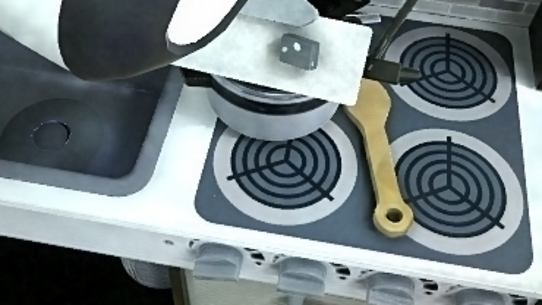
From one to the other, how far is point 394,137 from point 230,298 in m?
0.23

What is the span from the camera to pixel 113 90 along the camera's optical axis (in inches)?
25.09

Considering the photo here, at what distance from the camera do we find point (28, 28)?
0.18 m

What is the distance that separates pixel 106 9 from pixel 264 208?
0.33 m

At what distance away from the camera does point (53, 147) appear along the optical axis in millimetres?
595

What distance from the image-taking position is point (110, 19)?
0.17 m

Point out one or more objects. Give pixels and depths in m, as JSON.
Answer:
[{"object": "wooden utensil", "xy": [383, 166], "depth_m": 0.502}, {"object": "hob knob", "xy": [478, 302], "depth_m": 0.492}]

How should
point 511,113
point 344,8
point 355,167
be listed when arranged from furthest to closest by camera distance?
point 511,113 > point 355,167 > point 344,8

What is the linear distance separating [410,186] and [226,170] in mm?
148

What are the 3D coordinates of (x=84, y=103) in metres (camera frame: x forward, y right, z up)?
(0.627, -0.187, 0.049)

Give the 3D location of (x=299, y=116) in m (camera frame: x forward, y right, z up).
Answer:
(0.490, 0.022, 0.028)

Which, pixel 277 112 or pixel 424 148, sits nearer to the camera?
pixel 277 112

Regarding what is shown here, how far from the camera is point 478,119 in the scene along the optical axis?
0.55 m

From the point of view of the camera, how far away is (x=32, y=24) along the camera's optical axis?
17.7 centimetres

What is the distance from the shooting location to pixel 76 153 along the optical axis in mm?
590

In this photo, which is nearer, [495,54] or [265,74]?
[265,74]

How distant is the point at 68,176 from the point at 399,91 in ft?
0.96

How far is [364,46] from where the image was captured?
289 mm
